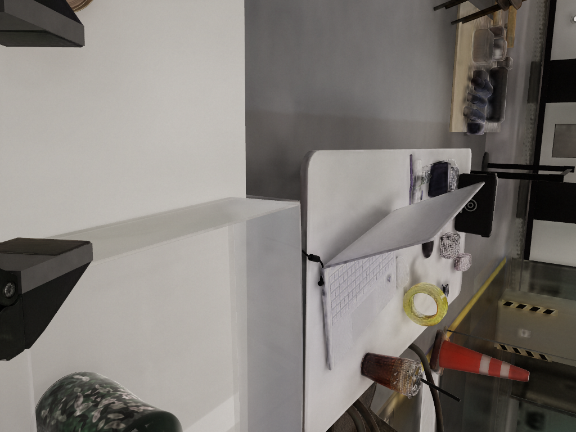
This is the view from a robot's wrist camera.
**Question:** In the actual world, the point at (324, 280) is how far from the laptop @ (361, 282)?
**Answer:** 170 millimetres.

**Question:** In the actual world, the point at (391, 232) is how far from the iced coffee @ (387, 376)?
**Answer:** 368 millimetres.

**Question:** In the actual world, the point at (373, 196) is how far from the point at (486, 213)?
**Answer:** 762 millimetres.

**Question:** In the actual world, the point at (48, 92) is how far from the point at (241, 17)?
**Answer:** 227 millimetres.

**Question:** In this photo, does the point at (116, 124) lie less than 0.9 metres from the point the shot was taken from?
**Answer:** Yep.

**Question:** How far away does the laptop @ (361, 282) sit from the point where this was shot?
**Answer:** 1020 millimetres.

